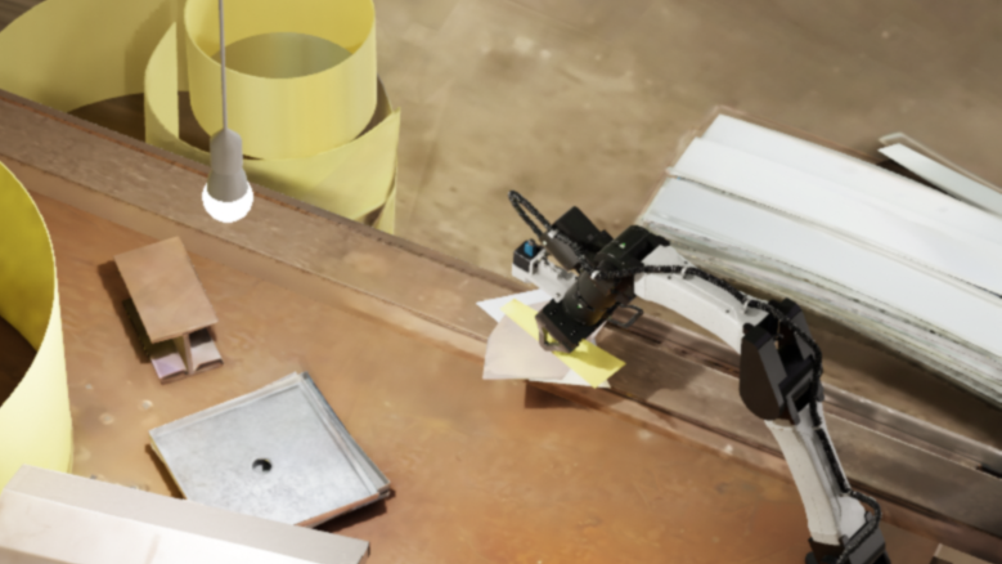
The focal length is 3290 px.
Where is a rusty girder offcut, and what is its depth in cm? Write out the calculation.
Location: (183, 336)
Endpoints: (140, 247), (199, 373)
Size in pixels = sqrt((199 - 140)^2 + (373 - 247)^2) = 139 px
True size ≈ 19.5 cm
Depth = focal length * true size / size in pixels = 3290 * 19.5 / 139 = 461.5 cm
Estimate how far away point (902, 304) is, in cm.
555.5
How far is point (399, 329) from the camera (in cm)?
460.7
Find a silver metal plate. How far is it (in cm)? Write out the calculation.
Location: (281, 415)
Endpoints: (182, 495), (342, 435)
Size in pixels = sqrt((342 - 182)^2 + (495 - 435)^2) = 171 px
True size ≈ 23.4 cm
Depth = focal length * true size / size in pixels = 3290 * 23.4 / 171 = 450.2 cm
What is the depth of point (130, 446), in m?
4.47
